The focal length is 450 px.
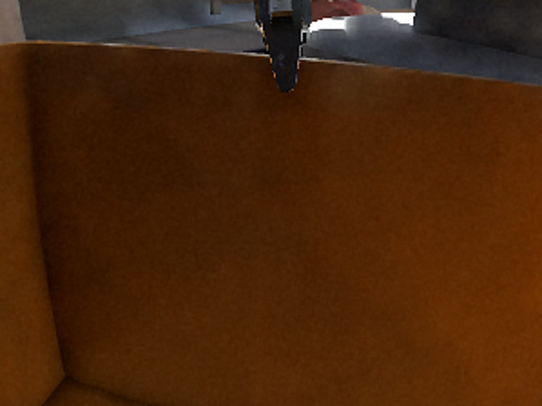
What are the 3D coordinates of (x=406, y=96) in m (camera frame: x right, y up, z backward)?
(0.071, 0.052, -0.224)

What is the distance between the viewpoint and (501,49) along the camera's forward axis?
1.439 ft

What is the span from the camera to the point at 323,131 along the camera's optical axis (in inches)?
9.31

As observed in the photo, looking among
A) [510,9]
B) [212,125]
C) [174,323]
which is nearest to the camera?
[212,125]

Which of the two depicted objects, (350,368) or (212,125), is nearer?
(212,125)

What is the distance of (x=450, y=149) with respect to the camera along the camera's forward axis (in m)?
0.23

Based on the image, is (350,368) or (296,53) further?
(350,368)

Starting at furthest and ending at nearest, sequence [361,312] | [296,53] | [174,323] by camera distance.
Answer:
[174,323] → [361,312] → [296,53]

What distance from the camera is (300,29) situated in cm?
19.6

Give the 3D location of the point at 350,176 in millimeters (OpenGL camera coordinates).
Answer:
(43, 13, -243)

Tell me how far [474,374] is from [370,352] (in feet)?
0.26

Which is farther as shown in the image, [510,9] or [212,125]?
[510,9]

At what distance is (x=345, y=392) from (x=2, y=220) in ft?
0.83

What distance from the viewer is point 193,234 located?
271 mm

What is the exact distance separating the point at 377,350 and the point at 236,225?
0.409ft

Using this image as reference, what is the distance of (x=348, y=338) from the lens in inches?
11.09

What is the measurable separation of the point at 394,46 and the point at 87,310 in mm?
382

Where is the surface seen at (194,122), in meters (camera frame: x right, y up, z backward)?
(-0.042, 0.044, -0.245)

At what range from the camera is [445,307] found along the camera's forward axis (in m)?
0.27

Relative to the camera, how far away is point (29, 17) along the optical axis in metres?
1.43

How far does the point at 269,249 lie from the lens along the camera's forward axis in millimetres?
266

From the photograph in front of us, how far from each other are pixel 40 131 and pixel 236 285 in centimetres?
15.9

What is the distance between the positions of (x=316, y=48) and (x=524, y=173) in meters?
0.31
